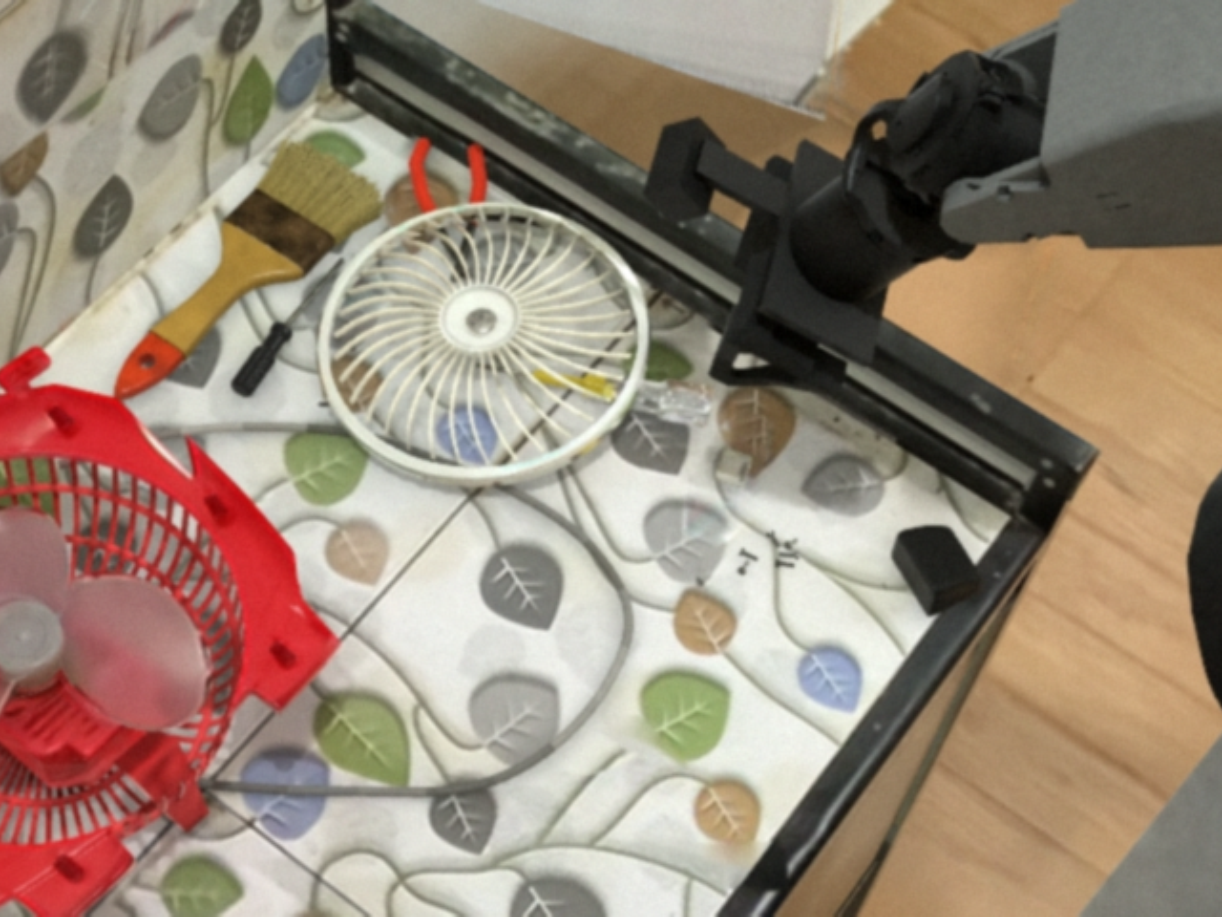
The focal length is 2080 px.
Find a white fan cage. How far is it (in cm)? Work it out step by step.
Position in the image: (487, 310)
Edge pixels: (315, 344), (650, 344)
Span in the image = 650 - 315 = 335 px
Real span ~ 19.3 cm
Distance = focal length * real span / span in the image = 2080 * 19.3 / 335 = 119.8 cm
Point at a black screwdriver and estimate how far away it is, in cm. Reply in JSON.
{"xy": [251, 379], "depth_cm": 118.0}
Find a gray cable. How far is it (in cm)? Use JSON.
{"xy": [590, 545], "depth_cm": 114.4}
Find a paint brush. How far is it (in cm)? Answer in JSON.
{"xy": [304, 226], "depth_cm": 123.7}
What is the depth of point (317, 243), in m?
1.230
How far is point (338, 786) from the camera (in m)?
1.066
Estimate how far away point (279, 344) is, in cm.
119.7
